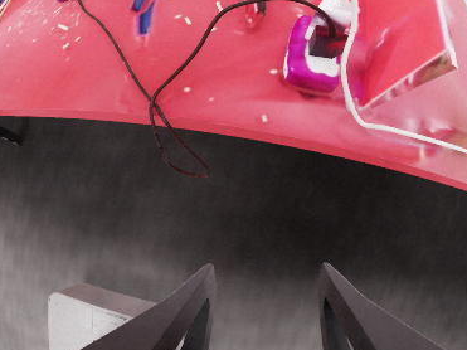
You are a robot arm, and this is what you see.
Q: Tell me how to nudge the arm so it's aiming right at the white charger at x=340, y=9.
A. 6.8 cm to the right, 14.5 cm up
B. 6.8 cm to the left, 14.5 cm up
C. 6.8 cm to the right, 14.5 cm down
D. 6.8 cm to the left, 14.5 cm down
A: A.
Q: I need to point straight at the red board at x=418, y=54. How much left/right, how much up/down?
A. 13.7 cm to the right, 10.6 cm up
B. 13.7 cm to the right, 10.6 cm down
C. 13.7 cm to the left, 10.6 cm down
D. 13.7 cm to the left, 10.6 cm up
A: A.
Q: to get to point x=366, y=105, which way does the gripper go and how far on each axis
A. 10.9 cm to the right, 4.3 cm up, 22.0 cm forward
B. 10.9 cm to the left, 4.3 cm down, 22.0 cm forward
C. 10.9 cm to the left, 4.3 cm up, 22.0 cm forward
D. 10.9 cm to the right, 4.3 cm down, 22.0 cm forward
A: A.
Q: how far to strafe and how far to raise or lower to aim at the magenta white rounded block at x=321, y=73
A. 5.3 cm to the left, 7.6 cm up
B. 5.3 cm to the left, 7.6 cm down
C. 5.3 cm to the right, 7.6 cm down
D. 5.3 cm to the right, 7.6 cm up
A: D.
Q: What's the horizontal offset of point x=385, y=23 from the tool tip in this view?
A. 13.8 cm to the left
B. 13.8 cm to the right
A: B.
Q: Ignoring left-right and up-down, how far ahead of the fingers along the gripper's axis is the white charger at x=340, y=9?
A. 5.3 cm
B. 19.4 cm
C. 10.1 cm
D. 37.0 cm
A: B.
